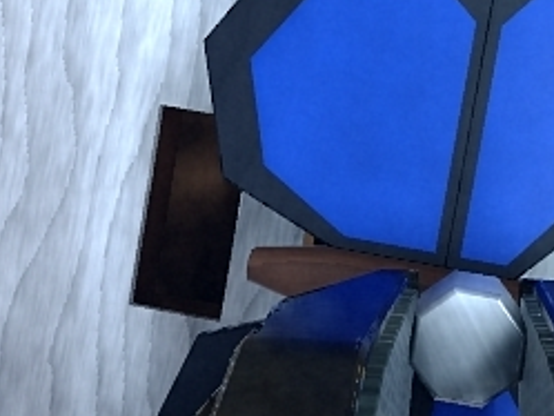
Q1. How far does pixel [390, 1] sit from pixel [161, 187]?
(A) 6.9 centimeters
(B) 14.7 centimeters
A1. A

Q2. Distance between pixel [397, 125] and pixel [61, 127] please
(A) 6.9 centimeters
(B) 14.1 centimeters
(C) 20.1 centimeters
(D) 9.9 centimeters
A2. A

Q3. Estimate depth: pixel [7, 250].
(A) 15.1 centimeters
(B) 25.4 centimeters
(C) 9.0 centimeters
A3. A

Q4. When you look at this photo, can you tell me which of the two, pixel [452, 394] or pixel [161, 187], is positioned farther away from the camera that took it?
(A) pixel [452, 394]
(B) pixel [161, 187]
A4. B

Q5. How far apart, point to point, are pixel [452, 394] and pixel [7, 250]?
(A) 6.1 centimeters
(B) 9.4 centimeters
(C) 14.6 centimeters
(D) 3.9 centimeters
A5. B

Q6. Out of pixel [390, 1] and pixel [61, 127], which is closer in?
(A) pixel [61, 127]
(B) pixel [390, 1]
A6. B

Q7. the depth at pixel [397, 125]?
(A) 16.0 centimeters
(B) 5.5 centimeters
(C) 3.3 centimeters
(D) 9.4 centimeters
A7. D

